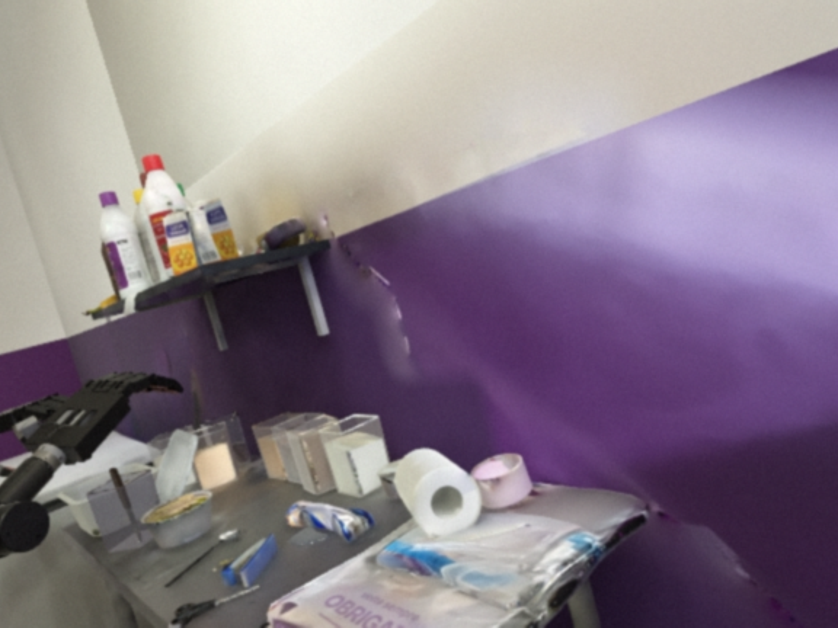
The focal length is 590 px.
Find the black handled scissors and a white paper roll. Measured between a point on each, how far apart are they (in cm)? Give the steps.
Black handled scissors: pixel (197, 611), depth ≈ 85.5 cm
White paper roll: pixel (437, 515), depth ≈ 82.9 cm
Difference in the image plane ≈ 37.5 cm
Depth difference = 85.5 - 82.9 = 2.6 cm
Total distance = √(difference in the image plane² + depth difference²) = √(37.5² + 2.6²) = 37.6 cm
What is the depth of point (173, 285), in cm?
112.4
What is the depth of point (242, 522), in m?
1.18
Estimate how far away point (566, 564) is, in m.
0.69
